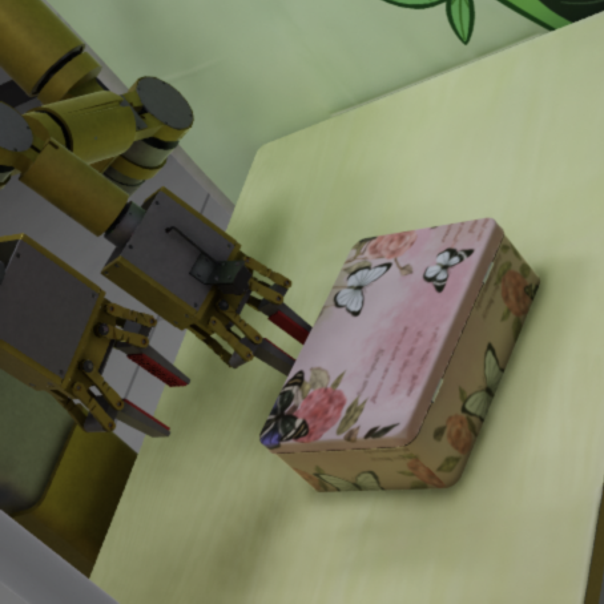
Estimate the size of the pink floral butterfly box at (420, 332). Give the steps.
Physical span ≈ 27.4 cm
Endpoints: (342, 490), (477, 219)
Apparent span = √((477 − 342)² + (490 − 219)²) = 303 px
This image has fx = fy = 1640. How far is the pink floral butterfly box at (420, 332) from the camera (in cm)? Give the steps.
Distance from the camera = focal length × physical span ÷ apparent span = 1640 × 27.4 ÷ 303 = 148.3 cm
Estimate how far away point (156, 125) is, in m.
1.69
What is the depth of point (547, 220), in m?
1.58
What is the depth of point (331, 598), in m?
1.40
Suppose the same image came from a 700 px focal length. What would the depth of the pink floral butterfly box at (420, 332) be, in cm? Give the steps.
Distance from the camera = focal length × physical span ÷ apparent span = 700 × 27.4 ÷ 303 = 63.3 cm
